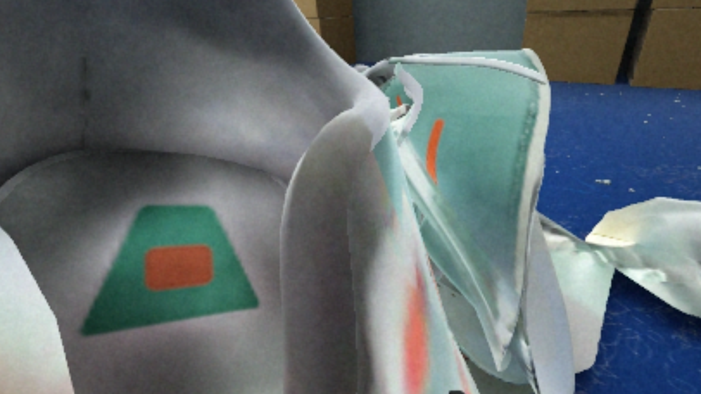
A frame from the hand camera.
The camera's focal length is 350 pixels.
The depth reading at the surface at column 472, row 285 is 24.4 cm.
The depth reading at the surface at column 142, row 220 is 11.4 cm.
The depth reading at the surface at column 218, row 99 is 11.3 cm.
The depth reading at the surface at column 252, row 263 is 12.3 cm.
